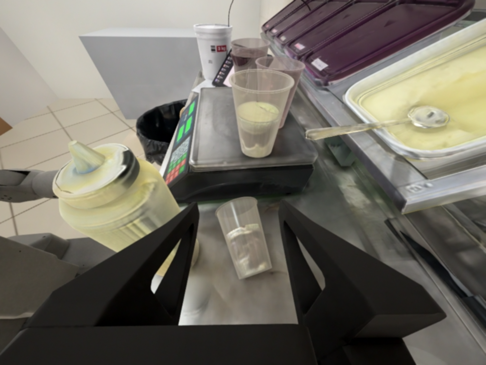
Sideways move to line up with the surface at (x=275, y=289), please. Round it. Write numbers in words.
Right two inches
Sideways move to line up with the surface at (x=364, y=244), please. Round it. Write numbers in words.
Right nine inches
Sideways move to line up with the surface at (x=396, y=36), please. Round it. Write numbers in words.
Right eight inches
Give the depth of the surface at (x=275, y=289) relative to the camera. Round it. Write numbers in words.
Ten inches
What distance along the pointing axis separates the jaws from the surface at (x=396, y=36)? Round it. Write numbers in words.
Eight inches
